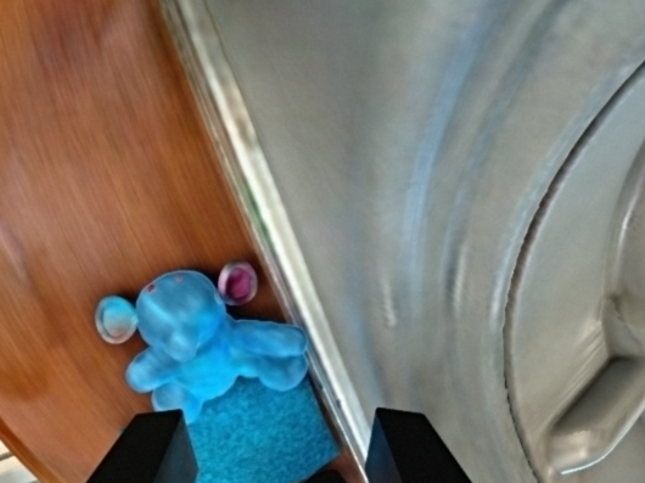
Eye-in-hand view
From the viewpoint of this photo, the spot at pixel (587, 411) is 11.8 centimetres away.
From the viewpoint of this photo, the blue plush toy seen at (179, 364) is 13.9 centimetres away.
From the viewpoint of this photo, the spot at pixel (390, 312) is 10.1 centimetres away.
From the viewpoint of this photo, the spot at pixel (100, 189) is 13.2 centimetres away.
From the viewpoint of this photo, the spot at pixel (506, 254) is 8.8 centimetres away.
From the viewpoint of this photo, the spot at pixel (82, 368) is 14.0 centimetres away.
